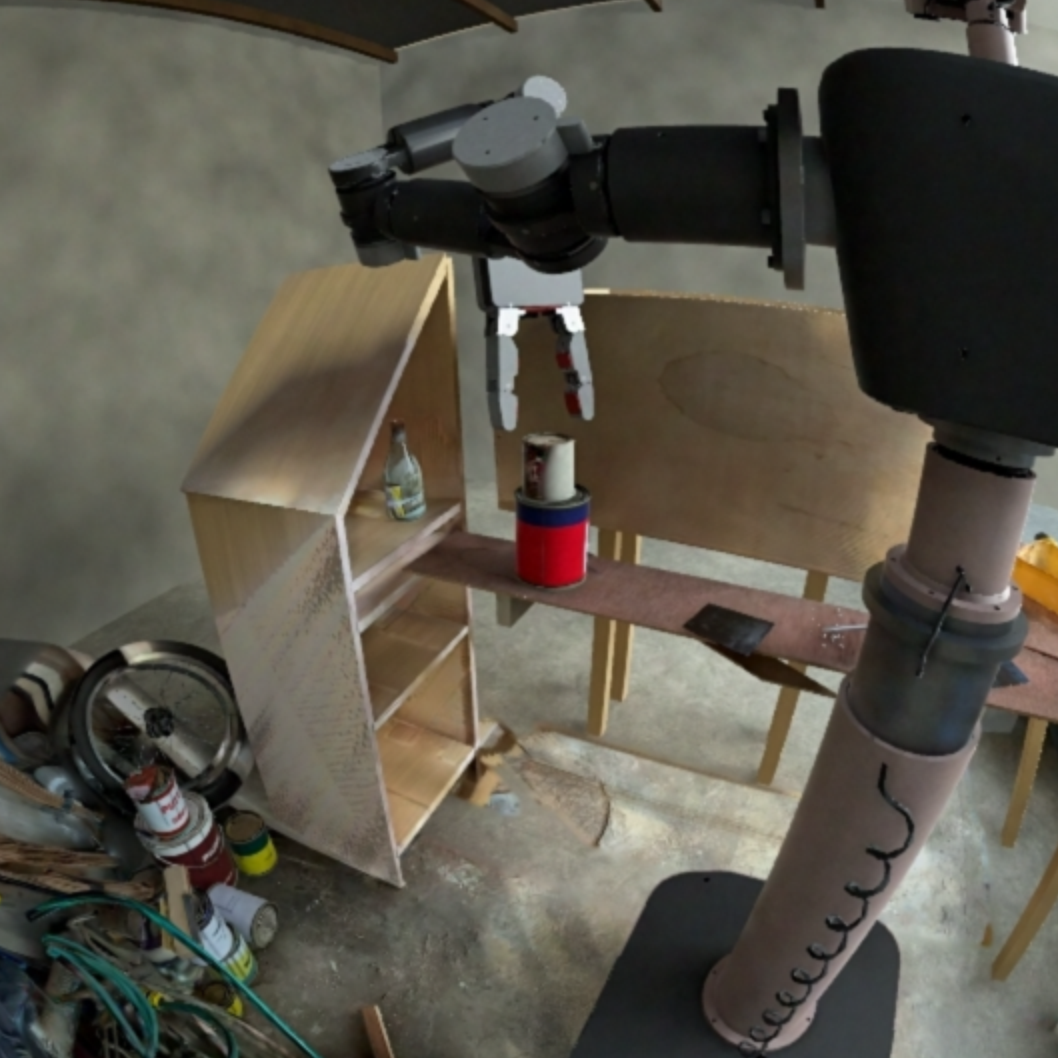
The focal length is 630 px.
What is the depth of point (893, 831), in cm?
46.6
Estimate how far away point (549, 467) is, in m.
0.81
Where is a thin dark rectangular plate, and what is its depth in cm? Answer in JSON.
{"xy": [709, 625], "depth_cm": 77.1}
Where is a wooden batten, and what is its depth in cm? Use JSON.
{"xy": [369, 1013], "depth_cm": 100.0}
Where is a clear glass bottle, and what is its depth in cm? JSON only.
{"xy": [405, 465], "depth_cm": 111.8}
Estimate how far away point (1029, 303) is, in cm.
25.2
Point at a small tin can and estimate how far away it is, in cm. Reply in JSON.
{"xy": [557, 469], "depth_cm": 81.3}
